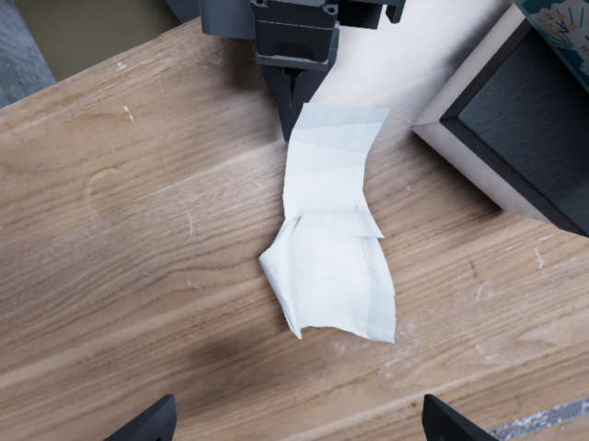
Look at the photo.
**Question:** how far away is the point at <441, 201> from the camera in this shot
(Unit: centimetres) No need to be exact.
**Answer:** About 28 cm

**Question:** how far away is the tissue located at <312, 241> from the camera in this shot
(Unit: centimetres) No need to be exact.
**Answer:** About 29 cm

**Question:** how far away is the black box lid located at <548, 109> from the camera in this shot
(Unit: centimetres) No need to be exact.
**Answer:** About 18 cm

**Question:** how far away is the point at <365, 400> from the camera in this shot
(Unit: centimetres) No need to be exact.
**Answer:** About 33 cm

